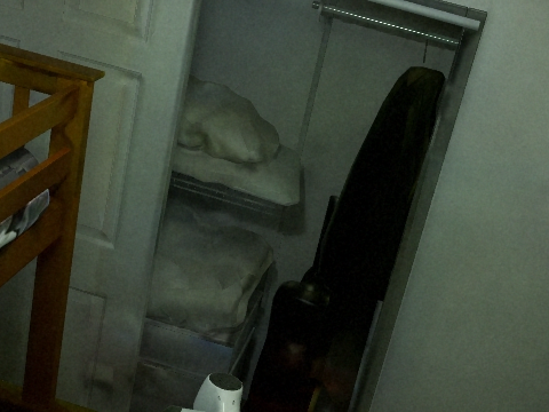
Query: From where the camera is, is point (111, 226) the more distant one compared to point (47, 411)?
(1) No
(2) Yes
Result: (2)
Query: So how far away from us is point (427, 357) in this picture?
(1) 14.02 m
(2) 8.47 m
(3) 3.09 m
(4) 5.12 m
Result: (3)
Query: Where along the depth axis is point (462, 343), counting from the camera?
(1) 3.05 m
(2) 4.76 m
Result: (1)
